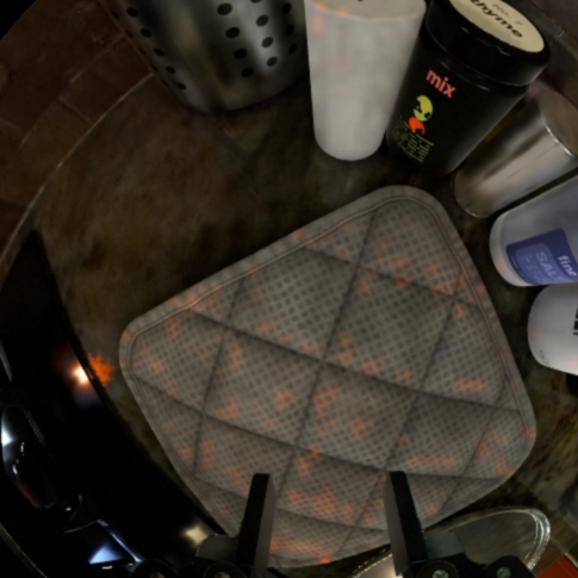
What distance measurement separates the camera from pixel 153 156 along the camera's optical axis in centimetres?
15.7

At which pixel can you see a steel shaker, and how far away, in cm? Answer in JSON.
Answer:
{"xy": [532, 156], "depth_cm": 6.5}

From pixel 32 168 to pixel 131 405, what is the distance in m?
0.208

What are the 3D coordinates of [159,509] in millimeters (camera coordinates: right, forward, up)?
(-99, 144, -156)

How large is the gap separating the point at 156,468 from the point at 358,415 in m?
0.140

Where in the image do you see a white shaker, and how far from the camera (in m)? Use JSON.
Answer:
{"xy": [371, 53], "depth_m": 0.062}

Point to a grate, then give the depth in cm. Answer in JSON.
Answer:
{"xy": [57, 451], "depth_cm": 13.3}

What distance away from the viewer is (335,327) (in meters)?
0.130

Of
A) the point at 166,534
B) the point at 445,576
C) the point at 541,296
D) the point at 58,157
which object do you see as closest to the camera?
the point at 445,576

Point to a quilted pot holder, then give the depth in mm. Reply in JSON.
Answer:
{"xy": [414, 334], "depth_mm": 122}

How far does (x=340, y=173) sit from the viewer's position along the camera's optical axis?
5.50 inches

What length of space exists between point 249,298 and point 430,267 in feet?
0.291

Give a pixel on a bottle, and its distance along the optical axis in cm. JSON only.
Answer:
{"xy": [529, 255], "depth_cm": 9.2}

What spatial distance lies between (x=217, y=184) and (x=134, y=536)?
25.3 centimetres

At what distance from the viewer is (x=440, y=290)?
124 millimetres

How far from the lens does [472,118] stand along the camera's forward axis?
2.95 inches

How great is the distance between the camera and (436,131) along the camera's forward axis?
3.64 inches

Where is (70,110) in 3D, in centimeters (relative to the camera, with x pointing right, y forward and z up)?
(-17.6, 14.2, 13.5)

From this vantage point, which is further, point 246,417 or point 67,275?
point 67,275

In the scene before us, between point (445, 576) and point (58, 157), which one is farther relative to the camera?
point (58, 157)

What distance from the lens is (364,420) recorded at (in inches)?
4.86

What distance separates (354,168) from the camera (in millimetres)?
139
